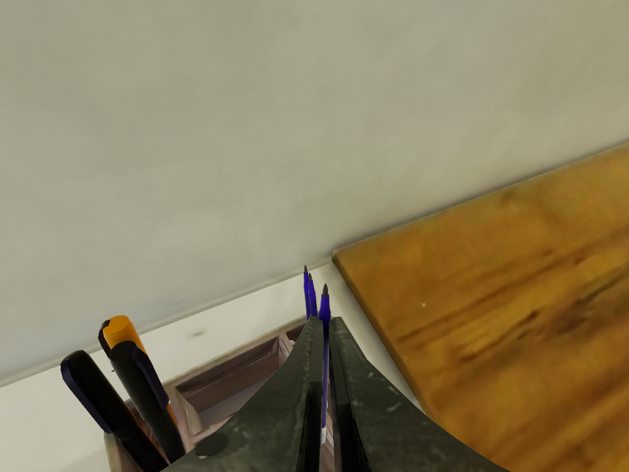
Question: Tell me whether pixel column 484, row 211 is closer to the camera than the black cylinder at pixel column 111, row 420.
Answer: No

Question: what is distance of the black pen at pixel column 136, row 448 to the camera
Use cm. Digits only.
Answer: 17.9

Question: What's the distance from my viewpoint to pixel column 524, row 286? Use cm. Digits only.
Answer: 33.8

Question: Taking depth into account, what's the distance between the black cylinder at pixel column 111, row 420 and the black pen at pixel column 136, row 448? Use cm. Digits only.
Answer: 2.2

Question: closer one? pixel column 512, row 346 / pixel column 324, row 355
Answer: pixel column 324, row 355

